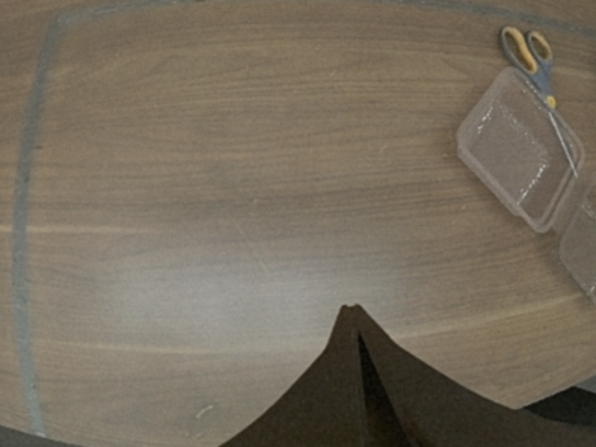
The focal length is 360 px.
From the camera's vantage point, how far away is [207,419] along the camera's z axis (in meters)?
0.29

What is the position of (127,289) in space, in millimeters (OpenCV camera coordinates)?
(-152, 61, 298)

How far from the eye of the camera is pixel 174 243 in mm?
304

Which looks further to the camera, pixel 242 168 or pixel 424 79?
pixel 424 79

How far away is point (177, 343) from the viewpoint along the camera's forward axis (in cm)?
29.6

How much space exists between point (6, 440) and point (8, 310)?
1491 mm

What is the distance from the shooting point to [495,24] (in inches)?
13.76

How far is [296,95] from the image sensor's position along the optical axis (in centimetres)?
32.3

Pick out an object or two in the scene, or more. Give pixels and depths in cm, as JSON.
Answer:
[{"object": "clear clamshell container", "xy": [509, 151], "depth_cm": 33.0}]

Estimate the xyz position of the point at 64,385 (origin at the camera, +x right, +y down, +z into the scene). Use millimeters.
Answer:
(-230, 164, 283)

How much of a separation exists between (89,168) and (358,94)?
268 mm

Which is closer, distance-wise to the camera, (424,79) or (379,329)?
(379,329)

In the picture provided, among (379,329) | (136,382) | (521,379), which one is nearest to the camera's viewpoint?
(379,329)

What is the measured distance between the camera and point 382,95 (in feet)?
1.08

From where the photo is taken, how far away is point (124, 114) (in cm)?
31.1

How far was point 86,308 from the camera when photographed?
0.961ft

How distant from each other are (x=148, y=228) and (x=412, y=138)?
0.26 m

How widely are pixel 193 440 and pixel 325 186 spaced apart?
0.872 ft
